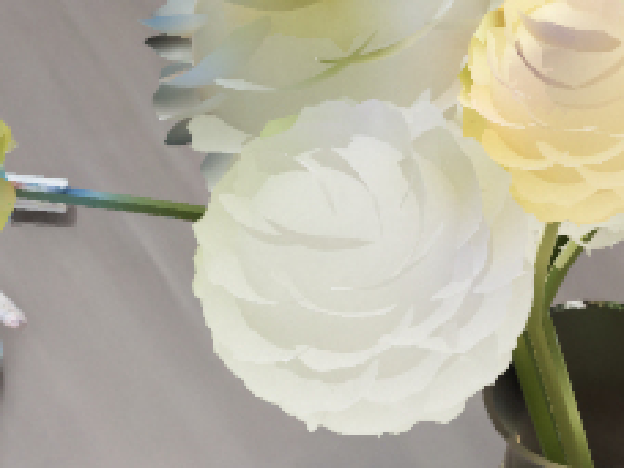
What is the true 3D distance from the spot at <299, 283> to the spot at <614, 132>?
[a] 0.11 metres
[b] 0.23 metres
[c] 0.05 metres
[d] 0.03 metres
Answer: [a] 0.11 metres
What's the camera's distance to the spot at <299, 283>?
[a] 1.74 metres
[b] 1.24 metres
Answer: [b] 1.24 metres
how far away is the spot at <614, 132> from the camera in this shot
[a] 1.27 metres
[b] 0.61 metres
Answer: [a] 1.27 metres
Camera distance of the spot at <258, 143>?
[a] 1.26 metres
[b] 0.83 metres
[c] 0.55 metres
Answer: [a] 1.26 metres
Tell me the distance between the camera and the spot at <425, 390>.
[a] 0.62 metres
[b] 1.26 metres
[c] 0.15 metres
[d] 0.31 metres
Answer: [b] 1.26 metres
Let me know the depth of the spot at <540, 28>.
[a] 1.27 metres
[b] 2.56 metres
Answer: [a] 1.27 metres
How far is the spot at <535, 324> from the spot at <425, 390>?
[a] 0.02 metres
[b] 0.13 metres
[c] 0.07 metres
[d] 0.04 metres
Answer: [b] 0.13 metres
Estimate how far the spot at <258, 143> lies from the spot at <507, 409> in the physical scene.
[a] 0.17 metres
[b] 0.09 metres
Answer: [a] 0.17 metres
